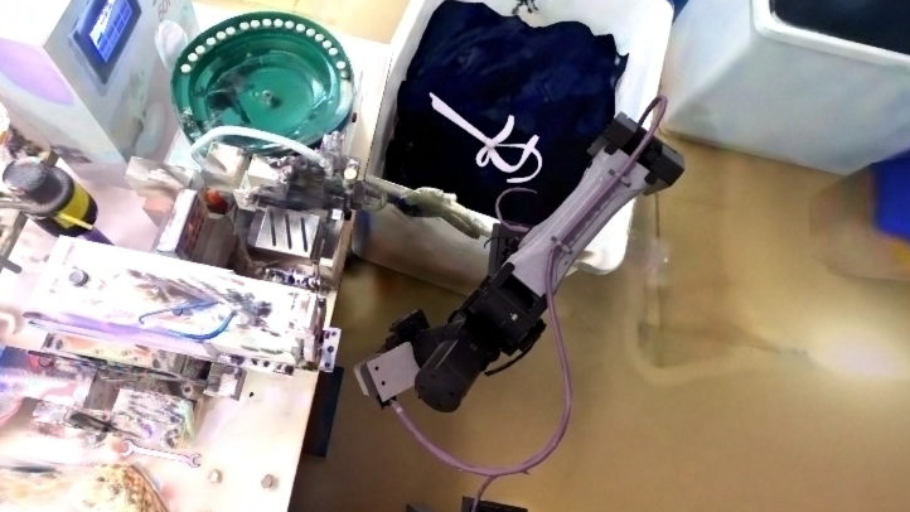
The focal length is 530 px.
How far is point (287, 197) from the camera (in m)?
0.916
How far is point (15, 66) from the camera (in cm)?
67.3
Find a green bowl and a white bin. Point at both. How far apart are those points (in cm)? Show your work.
Green bowl: pixel (304, 109), depth ≈ 89.0 cm
White bin: pixel (746, 97), depth ≈ 180.7 cm
Difference in the image plane ≈ 138.0 cm
Depth difference = 180.7 - 89.0 = 91.7 cm
Distance = sqrt(difference in the image plane^2 + depth difference^2) = sqrt(138.0^2 + 91.7^2) = 165.7 cm
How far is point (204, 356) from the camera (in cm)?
65.7
